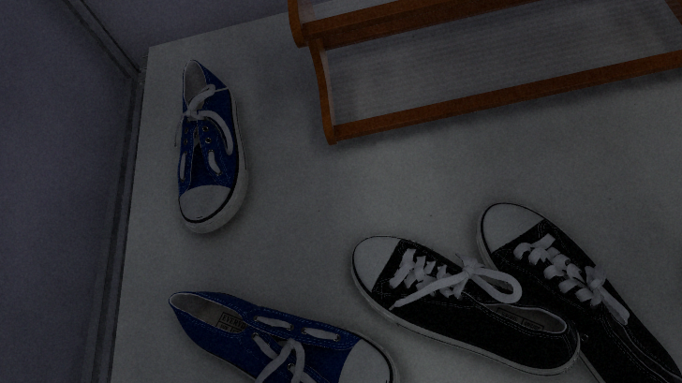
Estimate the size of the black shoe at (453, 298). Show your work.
Actual span: about 24.4 cm
Edges: (350, 262), (579, 344)
Apparent span = sqrt((579 - 350)^2 + (344 - 262)^2) = 243 px
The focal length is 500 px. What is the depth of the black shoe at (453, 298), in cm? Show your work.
Depth = focal length * actual span / apparent span = 500 * 24.4 / 243 = 50.2 cm
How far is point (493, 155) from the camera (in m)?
0.634
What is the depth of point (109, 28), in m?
0.834
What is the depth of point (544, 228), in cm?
53.0
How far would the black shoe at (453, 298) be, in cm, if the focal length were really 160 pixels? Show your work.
Depth = focal length * actual span / apparent span = 160 * 24.4 / 243 = 16.1 cm
